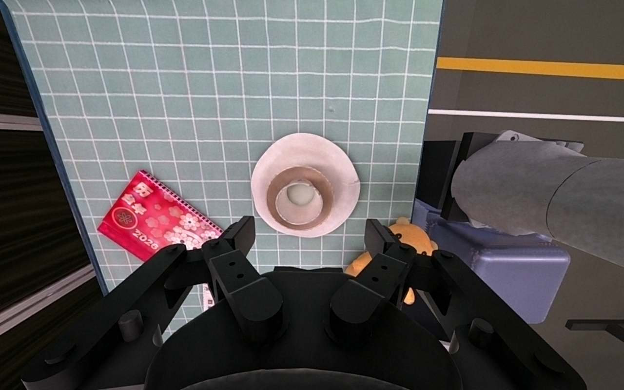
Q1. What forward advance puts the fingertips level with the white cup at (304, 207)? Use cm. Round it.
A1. 20 centimeters

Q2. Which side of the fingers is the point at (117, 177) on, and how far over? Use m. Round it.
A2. 0.38 meters left

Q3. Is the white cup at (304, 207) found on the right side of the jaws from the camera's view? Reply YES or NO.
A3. NO

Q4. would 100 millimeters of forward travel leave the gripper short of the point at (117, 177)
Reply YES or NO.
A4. YES

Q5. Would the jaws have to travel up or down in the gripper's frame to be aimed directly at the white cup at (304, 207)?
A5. Down

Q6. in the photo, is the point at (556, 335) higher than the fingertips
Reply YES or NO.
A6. NO

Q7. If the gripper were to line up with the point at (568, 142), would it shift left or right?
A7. Right

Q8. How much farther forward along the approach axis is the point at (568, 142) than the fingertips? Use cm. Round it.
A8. 17 centimeters

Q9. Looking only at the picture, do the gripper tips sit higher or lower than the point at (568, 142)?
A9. Lower

